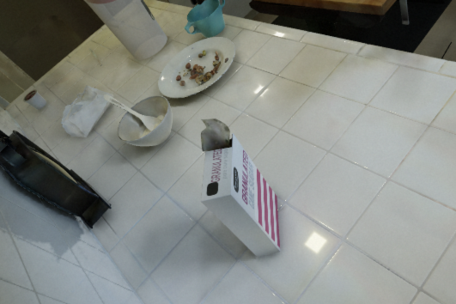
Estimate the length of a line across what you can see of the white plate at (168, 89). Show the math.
Actual size ~ 21.1 cm
Opposite edges: (160, 91), (233, 43)
Apparent size = sqrt((233 - 160)**2 + (91 - 43)**2) = 87 px
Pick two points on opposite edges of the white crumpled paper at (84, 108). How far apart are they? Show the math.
Actual size ~ 13.8 cm
Opposite edges: (67, 132), (99, 90)
Apparent size = sqrt((99 - 67)**2 + (132 - 90)**2) = 53 px
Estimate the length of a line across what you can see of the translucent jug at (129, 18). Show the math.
Actual size ~ 11.8 cm
Opposite edges: (113, 33), (145, 5)
Apparent size = sqrt((145 - 113)**2 + (33 - 5)**2) = 43 px
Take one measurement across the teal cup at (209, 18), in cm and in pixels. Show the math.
Actual size ~ 10.0 cm
Opposite edges: (187, 18), (224, 18)
Apparent size = 224 - 187 = 37 px
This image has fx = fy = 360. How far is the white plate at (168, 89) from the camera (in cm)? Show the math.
Distance = focal length * actual size / apparent size = 360 * 21.1 / 87 = 87.3 cm
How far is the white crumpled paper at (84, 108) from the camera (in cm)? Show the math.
Distance = focal length * actual size / apparent size = 360 * 13.8 / 53 = 93.7 cm
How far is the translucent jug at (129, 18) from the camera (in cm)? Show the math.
Distance = focal length * actual size / apparent size = 360 * 11.8 / 43 = 98.8 cm
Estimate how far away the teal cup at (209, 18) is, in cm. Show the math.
Distance = focal length * actual size / apparent size = 360 * 10.0 / 37 = 97.3 cm
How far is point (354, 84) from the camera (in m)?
0.667
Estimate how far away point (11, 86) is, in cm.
202.6
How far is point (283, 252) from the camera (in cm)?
52.1
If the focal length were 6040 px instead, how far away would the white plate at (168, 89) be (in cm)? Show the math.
Distance = focal length * actual size / apparent size = 6040 * 21.1 / 87 = 1464.9 cm
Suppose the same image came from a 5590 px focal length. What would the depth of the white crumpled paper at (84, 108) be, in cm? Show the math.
Distance = focal length * actual size / apparent size = 5590 * 13.8 / 53 = 1455.5 cm
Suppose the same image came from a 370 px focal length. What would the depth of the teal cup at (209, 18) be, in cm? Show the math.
Distance = focal length * actual size / apparent size = 370 * 10.0 / 37 = 100.0 cm
